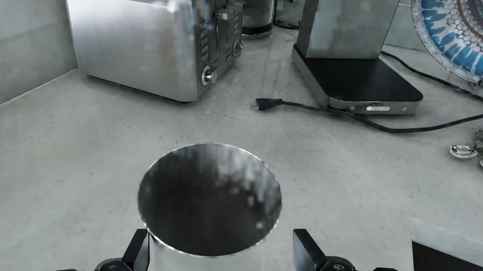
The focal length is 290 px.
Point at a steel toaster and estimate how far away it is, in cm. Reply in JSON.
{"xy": [132, 13], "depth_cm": 46.3}
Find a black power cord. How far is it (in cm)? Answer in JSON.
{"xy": [264, 103], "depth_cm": 52.1}
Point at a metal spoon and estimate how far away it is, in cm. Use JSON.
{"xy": [465, 154], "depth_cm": 43.8}
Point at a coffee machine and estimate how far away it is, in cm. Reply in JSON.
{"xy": [339, 29], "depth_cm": 59.8}
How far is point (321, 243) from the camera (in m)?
0.315
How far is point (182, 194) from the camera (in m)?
0.213
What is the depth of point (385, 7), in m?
0.576
